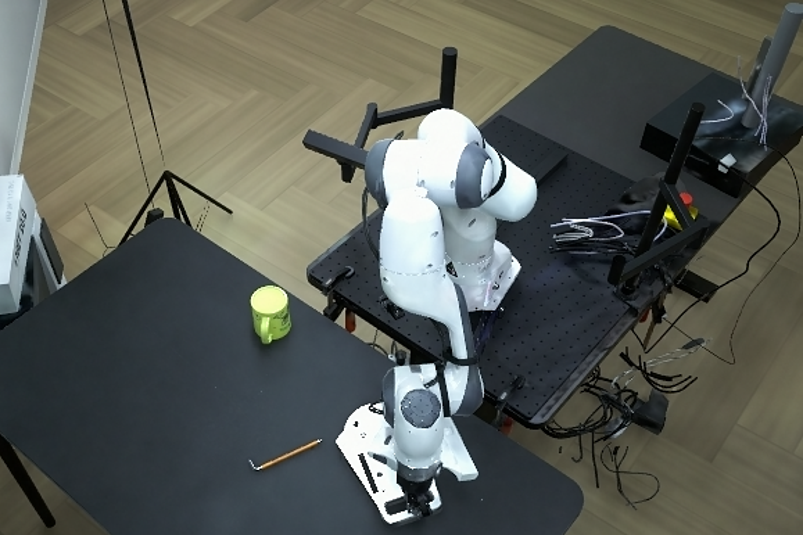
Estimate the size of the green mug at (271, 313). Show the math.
Real span ~ 12.3 cm
Edges: (267, 287), (275, 339)
Span in pixels = sqrt((275 - 267)**2 + (339 - 287)**2) = 53 px
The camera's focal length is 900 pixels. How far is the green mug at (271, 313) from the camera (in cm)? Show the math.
Depth = focal length * real span / span in pixels = 900 * 12.3 / 53 = 208.9 cm
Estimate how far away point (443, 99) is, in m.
2.193
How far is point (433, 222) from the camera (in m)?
1.439
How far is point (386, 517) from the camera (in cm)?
178.4
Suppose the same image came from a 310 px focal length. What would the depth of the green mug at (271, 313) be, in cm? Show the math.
Depth = focal length * real span / span in pixels = 310 * 12.3 / 53 = 71.9 cm
